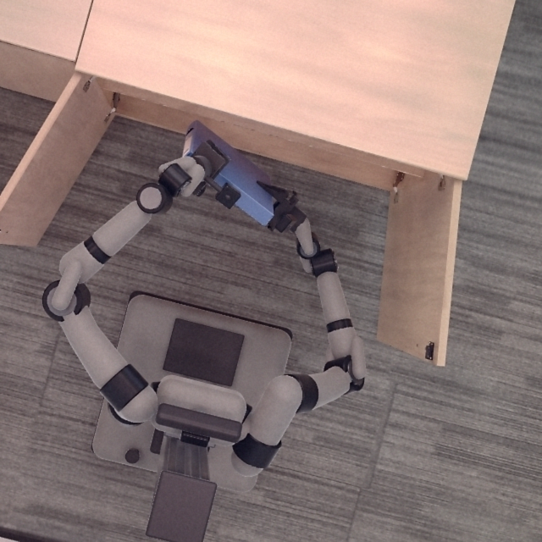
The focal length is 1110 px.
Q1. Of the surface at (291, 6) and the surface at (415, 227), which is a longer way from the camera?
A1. The surface at (415, 227)

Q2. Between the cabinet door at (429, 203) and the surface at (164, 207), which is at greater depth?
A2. The cabinet door at (429, 203)

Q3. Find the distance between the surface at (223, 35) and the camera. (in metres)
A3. Approximately 2.42 m

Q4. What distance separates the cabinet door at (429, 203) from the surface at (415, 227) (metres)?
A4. Approximately 0.16 m

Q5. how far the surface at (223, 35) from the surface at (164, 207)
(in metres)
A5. Approximately 0.42 m

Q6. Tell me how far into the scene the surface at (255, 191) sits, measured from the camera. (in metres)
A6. Approximately 2.57 m

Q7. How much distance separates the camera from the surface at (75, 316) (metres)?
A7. Approximately 2.31 m

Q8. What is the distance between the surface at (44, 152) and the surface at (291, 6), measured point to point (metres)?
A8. Approximately 0.64 m

